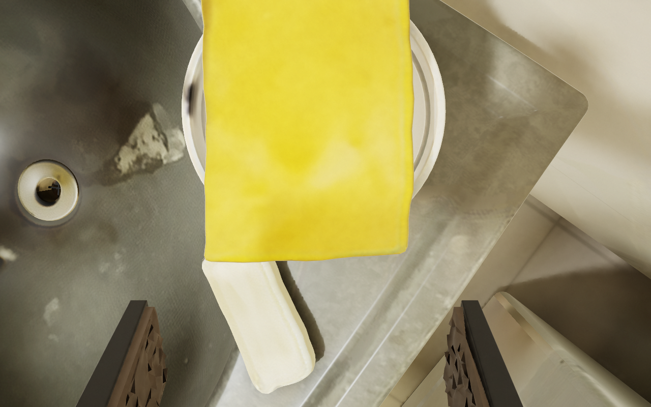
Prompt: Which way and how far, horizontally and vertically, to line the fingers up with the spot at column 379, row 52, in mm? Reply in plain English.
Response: That's 23 millimeters right and 49 millimeters up.

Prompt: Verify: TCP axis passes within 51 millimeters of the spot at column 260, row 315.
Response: no

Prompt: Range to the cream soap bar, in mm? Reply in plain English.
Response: 345 millimeters from the camera.

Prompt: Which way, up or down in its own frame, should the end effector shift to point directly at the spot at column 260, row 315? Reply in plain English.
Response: The gripper should go down.

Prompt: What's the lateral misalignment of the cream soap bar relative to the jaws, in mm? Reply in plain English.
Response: 27 millimeters left, roughly.

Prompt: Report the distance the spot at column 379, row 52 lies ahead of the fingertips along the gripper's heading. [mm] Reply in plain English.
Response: Roughly 87 millimeters.

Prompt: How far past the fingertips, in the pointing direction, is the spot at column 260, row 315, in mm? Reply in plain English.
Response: Close to 149 millimeters.

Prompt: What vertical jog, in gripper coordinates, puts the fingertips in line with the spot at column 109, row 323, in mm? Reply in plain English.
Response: You'd move 264 millimeters down.

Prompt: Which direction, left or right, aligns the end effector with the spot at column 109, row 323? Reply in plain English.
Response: It's left for the spot at column 109, row 323.

